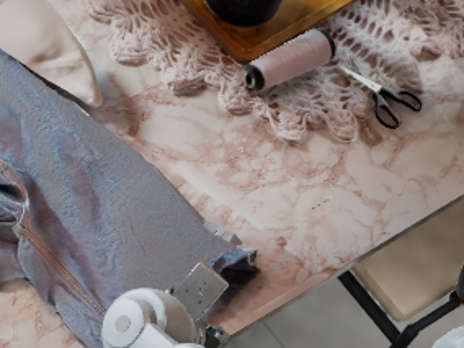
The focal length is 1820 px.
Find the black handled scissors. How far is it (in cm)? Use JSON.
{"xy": [366, 79], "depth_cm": 252.7}
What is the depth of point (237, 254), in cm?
232.6
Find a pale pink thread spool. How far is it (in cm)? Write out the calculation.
Location: (280, 59)
Edges: (246, 82), (333, 39)
Size in the image = sqrt((333 - 246)^2 + (82 - 39)^2) = 97 px
True size: about 13.9 cm
Distance from the camera = focal length * true size / size in the image = 1820 * 13.9 / 97 = 260.8 cm
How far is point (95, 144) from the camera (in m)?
2.35
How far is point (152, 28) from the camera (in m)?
2.47
